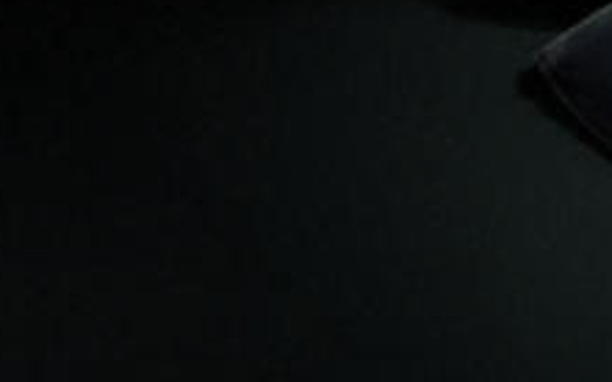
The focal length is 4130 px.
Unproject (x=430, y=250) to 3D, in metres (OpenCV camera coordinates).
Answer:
(0.018, 0.009, 0.591)

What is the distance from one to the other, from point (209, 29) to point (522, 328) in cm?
9.9

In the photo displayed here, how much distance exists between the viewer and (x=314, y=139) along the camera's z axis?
0.619m

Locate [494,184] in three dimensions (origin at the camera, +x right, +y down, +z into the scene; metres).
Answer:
(0.028, -0.001, 0.604)

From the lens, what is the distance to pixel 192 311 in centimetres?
58.7

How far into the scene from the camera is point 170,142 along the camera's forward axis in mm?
622

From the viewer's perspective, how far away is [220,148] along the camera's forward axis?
0.620 m

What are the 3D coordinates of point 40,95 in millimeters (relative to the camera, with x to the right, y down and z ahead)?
(-41, -15, 638)

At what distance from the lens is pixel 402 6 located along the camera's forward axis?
650 mm

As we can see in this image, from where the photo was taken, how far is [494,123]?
61.8cm

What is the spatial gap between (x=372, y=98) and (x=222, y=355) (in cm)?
6.5

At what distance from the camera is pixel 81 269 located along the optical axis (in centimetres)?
59.8

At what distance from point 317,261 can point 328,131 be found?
0.112 feet

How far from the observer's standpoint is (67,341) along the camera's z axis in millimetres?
585

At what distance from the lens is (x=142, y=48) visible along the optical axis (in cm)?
64.8
